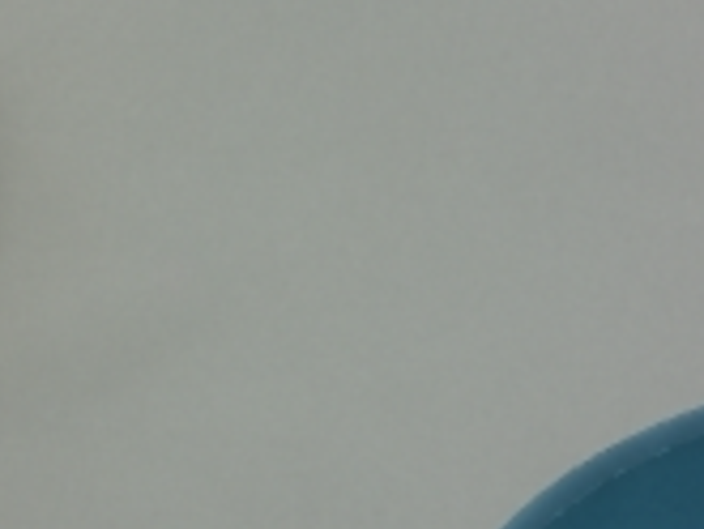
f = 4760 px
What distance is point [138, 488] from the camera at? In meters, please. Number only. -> 0.772
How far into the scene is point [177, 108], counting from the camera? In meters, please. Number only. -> 0.858
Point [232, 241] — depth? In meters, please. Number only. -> 0.825
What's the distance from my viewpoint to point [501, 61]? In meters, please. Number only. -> 0.866
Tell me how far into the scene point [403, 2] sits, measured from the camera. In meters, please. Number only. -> 0.883
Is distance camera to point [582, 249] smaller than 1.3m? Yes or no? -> Yes
